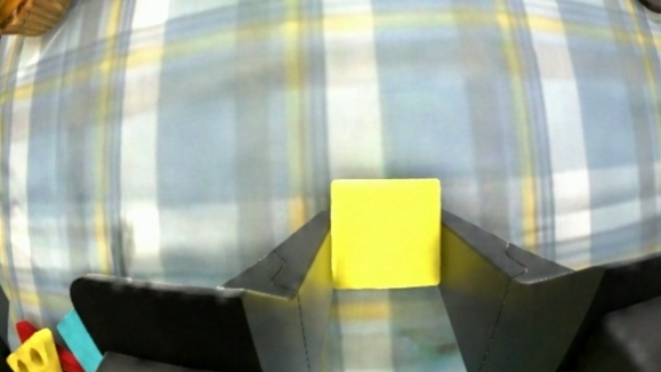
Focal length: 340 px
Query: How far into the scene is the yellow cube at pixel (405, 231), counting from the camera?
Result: About 3.6 in.
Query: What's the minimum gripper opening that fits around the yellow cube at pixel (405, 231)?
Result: About 1.2 in.
